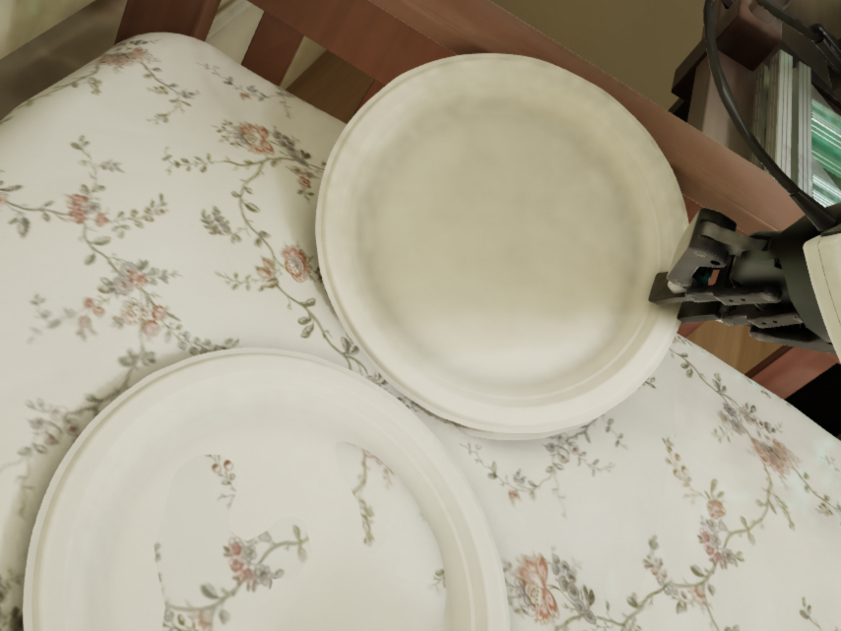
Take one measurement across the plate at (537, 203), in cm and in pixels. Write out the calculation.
Real size ≈ 25.1 cm
Opposite edges: (485, 430), (515, 55)
Size in the image = √((515 - 485)² + (430 - 55)²) = 376 px
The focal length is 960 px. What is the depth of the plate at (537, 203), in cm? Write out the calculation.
Depth = focal length × real size / size in the image = 960 × 25.1 / 376 = 64.1 cm
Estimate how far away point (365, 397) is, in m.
0.552
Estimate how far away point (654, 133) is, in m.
0.694
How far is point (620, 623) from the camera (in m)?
0.568
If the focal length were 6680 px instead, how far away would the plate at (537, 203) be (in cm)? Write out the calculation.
Depth = focal length × real size / size in the image = 6680 × 25.1 / 376 = 445.9 cm
